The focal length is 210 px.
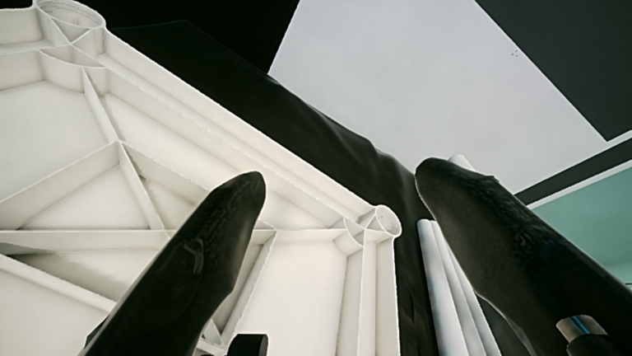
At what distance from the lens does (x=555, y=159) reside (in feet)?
2.013

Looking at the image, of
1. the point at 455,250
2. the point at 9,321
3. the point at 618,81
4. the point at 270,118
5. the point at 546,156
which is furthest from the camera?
the point at 546,156

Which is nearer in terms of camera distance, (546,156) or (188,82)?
(188,82)

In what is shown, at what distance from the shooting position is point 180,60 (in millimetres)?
376

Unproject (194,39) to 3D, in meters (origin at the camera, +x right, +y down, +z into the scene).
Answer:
(-0.247, -0.282, 0.437)

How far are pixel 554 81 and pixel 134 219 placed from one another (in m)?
0.822

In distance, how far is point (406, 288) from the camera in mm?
346

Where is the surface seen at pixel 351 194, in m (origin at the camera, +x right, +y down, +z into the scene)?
(0.059, 0.028, 0.355)

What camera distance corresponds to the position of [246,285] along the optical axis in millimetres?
214

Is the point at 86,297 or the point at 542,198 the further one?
the point at 542,198

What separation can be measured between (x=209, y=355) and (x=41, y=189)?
0.210m

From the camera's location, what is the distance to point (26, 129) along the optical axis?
7.83 inches

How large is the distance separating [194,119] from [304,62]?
1.188 ft

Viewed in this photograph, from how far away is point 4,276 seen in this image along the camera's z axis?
14.5cm

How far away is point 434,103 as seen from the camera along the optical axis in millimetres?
573

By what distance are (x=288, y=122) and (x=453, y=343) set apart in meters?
0.440

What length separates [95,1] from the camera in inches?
26.98
